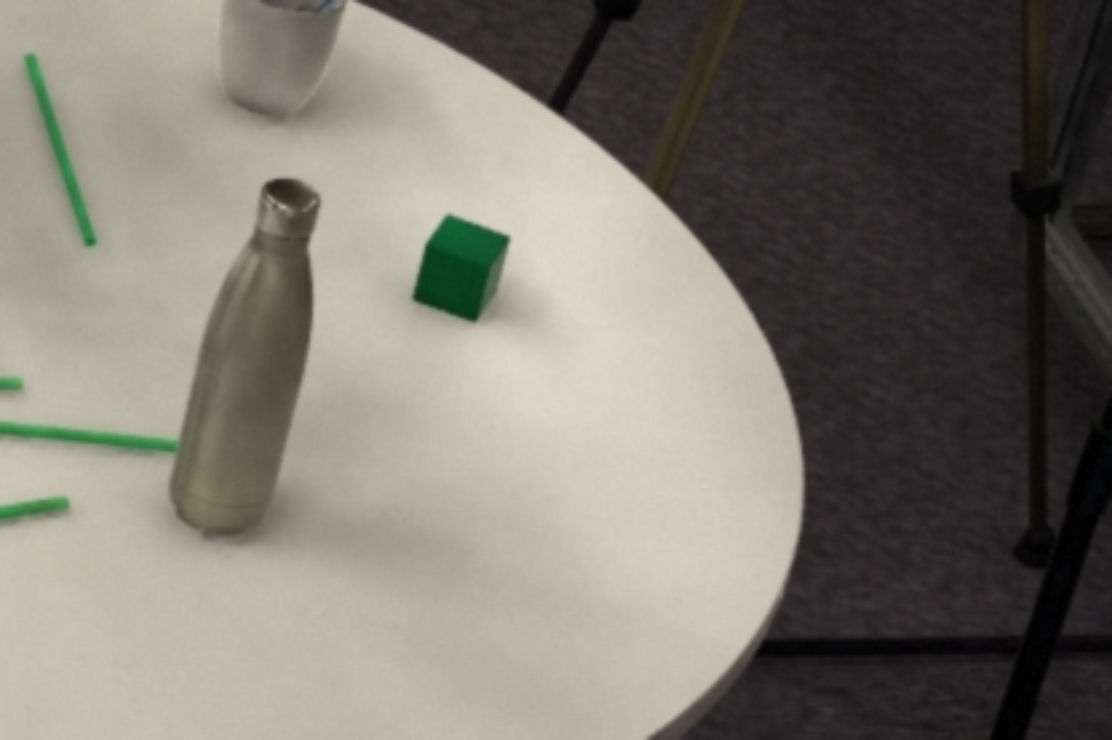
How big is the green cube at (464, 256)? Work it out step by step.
Actual span ≈ 6.7 cm
Opposite edges: (446, 311), (475, 224)
Span in pixels = √((475 - 446)² + (311 - 224)²) = 92 px
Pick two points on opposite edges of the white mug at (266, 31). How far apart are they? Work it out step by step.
Actual span ≈ 9.0 cm
Opposite edges: (217, 20), (336, 47)
Span in pixels = √((336 - 217)² + (47 - 20)²) = 122 px
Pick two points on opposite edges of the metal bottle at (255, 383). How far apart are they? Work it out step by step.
Actual span ≈ 6.9 cm
Opposite edges: (195, 369), (299, 394)
Span in pixels = √((299 - 195)² + (394 - 369)²) = 107 px
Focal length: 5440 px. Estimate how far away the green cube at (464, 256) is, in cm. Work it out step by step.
Depth = focal length · actual span / span in pixels = 5440 · 6.7 / 92 = 396.2 cm
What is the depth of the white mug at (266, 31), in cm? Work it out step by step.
Depth = focal length · actual span / span in pixels = 5440 · 9.0 / 122 = 401.3 cm
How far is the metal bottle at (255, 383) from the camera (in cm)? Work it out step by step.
Depth = focal length · actual span / span in pixels = 5440 · 6.9 / 107 = 350.8 cm
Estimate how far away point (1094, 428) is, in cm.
381.5
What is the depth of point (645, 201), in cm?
403.9
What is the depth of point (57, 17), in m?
4.101
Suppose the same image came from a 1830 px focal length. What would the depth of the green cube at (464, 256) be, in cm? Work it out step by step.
Depth = focal length · actual span / span in pixels = 1830 · 6.7 / 92 = 133.3 cm
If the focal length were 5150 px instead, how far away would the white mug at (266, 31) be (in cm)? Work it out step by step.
Depth = focal length · actual span / span in pixels = 5150 · 9.0 / 122 = 379.9 cm
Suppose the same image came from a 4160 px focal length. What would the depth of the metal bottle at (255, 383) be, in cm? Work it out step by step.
Depth = focal length · actual span / span in pixels = 4160 · 6.9 / 107 = 268.3 cm
